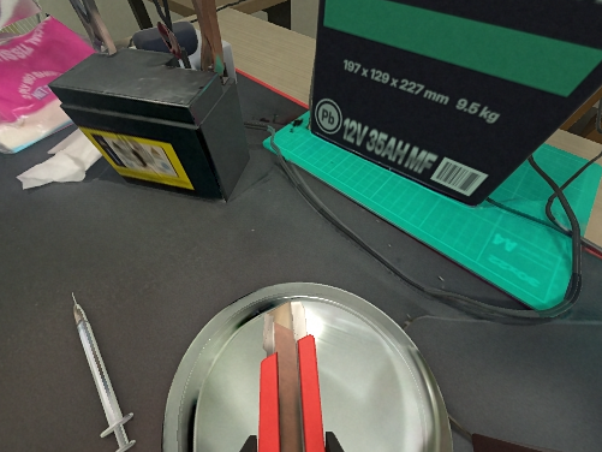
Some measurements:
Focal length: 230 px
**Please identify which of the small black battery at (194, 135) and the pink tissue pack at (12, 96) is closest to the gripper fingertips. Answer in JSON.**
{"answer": "small black battery"}

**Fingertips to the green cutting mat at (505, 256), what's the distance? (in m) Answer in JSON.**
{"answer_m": 0.212}

